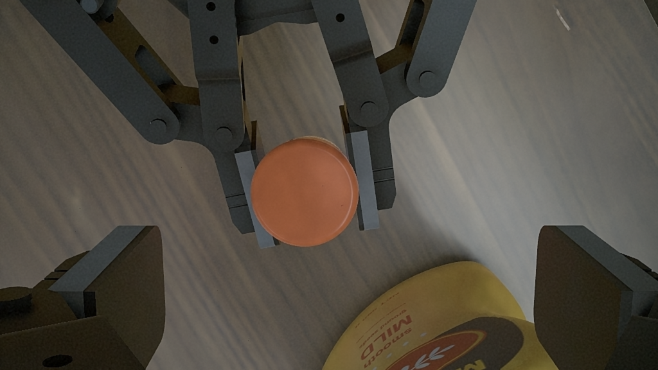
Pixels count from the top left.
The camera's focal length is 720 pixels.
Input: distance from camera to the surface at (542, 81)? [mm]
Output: 323
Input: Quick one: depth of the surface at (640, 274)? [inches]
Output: 4.0
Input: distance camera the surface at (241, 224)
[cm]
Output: 23.4
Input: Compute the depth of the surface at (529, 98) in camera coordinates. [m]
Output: 0.324
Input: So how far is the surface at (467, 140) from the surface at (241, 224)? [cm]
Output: 13.3
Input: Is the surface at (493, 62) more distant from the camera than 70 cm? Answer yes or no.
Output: No.
